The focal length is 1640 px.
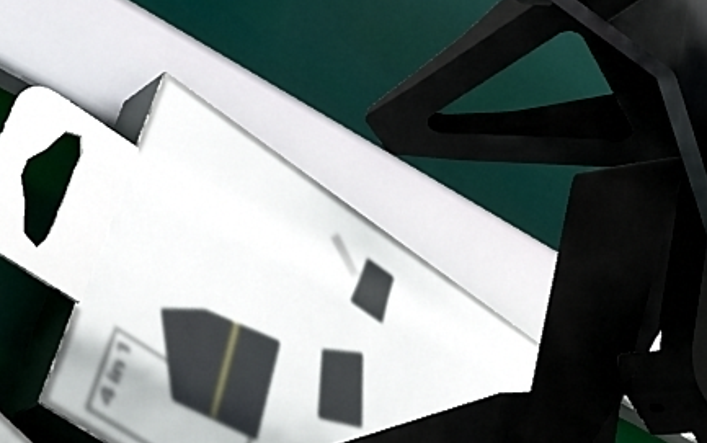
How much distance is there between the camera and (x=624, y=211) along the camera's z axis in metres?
0.30

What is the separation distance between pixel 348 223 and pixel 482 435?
136 mm

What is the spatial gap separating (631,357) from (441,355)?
14.1 cm

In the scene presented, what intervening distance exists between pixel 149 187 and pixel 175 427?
0.06 m

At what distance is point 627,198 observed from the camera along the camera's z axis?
0.30 meters

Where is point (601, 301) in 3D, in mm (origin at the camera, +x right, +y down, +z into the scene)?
(44, 14, 293)

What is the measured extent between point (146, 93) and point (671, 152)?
0.407 ft

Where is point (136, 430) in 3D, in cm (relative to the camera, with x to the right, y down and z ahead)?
(-4.7, 4.5, 34.7)

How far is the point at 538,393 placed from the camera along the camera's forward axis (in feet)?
0.93

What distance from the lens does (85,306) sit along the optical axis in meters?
0.35

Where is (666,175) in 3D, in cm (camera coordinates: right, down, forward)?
(5.6, -0.8, 30.1)

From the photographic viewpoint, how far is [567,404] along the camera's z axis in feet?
0.92

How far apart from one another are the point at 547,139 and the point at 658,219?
0.320 feet

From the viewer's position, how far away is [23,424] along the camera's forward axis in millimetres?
343

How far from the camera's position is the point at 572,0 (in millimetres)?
266

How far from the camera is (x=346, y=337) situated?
1.307 ft

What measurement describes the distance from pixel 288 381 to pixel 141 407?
4.3cm

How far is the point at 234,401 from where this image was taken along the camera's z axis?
368 mm
